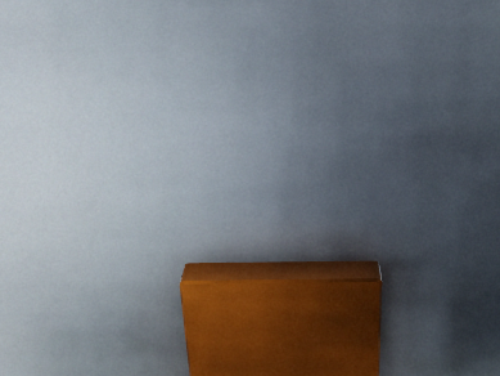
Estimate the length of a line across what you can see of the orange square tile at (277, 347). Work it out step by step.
True size ~ 2.6 cm
Opposite edges: (186, 347), (380, 347)
Size in the image = 380 - 186 = 194 px
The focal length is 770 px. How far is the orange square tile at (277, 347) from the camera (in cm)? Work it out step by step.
Depth = focal length * true size / size in the image = 770 * 2.6 / 194 = 10.3 cm
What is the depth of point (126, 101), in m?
0.092
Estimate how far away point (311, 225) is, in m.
0.100
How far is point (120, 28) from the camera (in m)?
0.088
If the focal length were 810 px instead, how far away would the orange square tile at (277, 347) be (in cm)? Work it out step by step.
Depth = focal length * true size / size in the image = 810 * 2.6 / 194 = 10.9 cm
